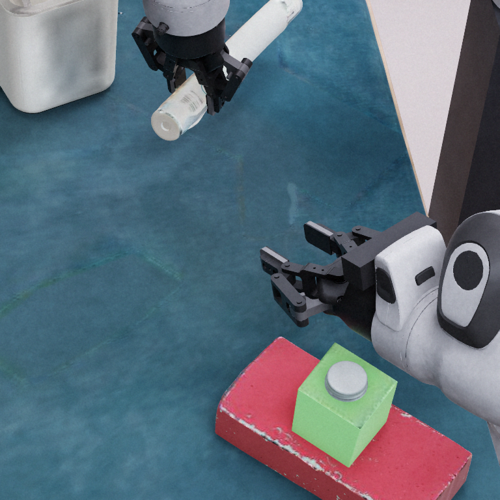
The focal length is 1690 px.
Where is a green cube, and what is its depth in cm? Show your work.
Position in the image: (323, 413)
Edge pixels: (315, 445), (369, 363)
Apparent span = √((369 - 315)² + (445 - 363)²) = 98 px
Actual span ≈ 9.6 cm
Distance = focal length · actual span / apparent span = 1690 · 9.6 / 98 = 165.6 cm
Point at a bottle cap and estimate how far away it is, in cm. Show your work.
Position in the image: (349, 384)
Edge pixels: (325, 381), (367, 381)
Apparent span = 367 - 325 = 42 px
Actual span ≈ 4.0 cm
Distance = focal length · actual span / apparent span = 1690 · 4.0 / 42 = 161.0 cm
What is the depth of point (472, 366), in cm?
139.8
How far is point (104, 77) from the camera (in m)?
1.984
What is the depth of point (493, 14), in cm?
214.4
